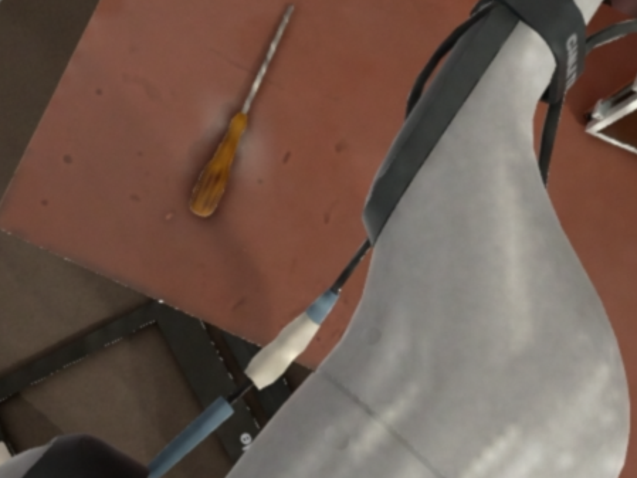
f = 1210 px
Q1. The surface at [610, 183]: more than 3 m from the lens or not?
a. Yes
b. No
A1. b. No

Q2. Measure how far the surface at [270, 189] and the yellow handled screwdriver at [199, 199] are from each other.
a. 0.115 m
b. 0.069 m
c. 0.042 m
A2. b. 0.069 m

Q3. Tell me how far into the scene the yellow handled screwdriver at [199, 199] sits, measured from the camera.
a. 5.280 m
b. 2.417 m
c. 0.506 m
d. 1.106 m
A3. d. 1.106 m

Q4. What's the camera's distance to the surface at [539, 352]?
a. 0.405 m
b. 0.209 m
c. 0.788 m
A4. a. 0.405 m

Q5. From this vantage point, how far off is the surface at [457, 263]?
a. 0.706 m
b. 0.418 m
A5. b. 0.418 m

